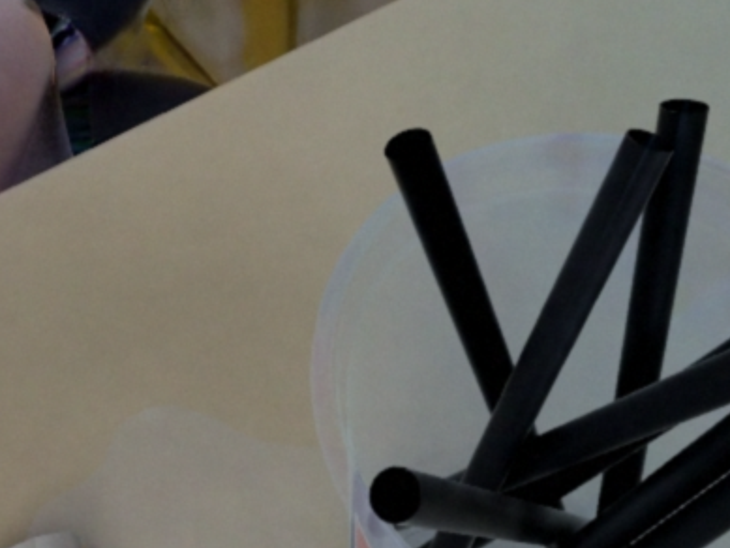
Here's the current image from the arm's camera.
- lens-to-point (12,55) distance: 49.6 centimetres
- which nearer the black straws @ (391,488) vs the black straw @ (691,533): The black straws
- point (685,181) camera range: 24.6 centimetres
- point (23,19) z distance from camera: 52.1 centimetres
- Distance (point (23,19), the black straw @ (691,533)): 42.9 centimetres
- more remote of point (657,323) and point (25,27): Point (25,27)
